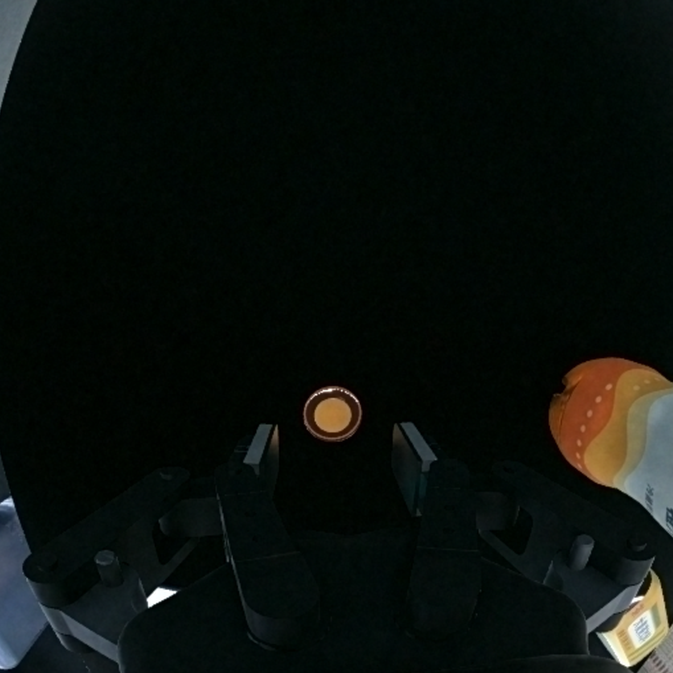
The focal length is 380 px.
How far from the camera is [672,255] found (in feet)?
0.61

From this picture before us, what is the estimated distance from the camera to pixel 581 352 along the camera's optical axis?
0.632ft

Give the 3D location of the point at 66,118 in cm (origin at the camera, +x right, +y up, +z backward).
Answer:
(-16.1, 12.8, -15.8)

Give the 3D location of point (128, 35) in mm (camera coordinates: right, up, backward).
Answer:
(-125, 180, -151)

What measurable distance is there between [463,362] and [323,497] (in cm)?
10.5

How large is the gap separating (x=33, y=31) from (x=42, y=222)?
0.16m

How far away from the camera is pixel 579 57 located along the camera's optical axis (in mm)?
164

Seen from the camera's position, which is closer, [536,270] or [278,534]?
[278,534]

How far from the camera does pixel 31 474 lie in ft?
0.63

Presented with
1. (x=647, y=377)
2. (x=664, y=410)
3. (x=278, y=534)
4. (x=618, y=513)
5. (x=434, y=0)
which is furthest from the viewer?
(x=618, y=513)

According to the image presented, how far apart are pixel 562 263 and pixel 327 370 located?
14.3 cm

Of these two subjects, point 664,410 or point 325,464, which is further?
point 325,464

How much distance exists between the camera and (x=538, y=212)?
0.588 feet

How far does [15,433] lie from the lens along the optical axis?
0.611 ft

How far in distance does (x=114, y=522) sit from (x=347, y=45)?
227mm

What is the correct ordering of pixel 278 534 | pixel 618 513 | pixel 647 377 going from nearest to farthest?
pixel 278 534 → pixel 647 377 → pixel 618 513

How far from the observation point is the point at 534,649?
0.133ft

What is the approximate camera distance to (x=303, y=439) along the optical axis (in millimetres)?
192

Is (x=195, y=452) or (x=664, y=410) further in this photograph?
(x=195, y=452)

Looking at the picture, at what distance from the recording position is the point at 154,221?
6.75 inches

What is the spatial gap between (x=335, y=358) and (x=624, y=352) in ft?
0.61

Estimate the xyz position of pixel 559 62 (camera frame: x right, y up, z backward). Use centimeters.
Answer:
(14.6, 16.8, -16.5)

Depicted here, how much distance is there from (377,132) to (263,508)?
0.17 m
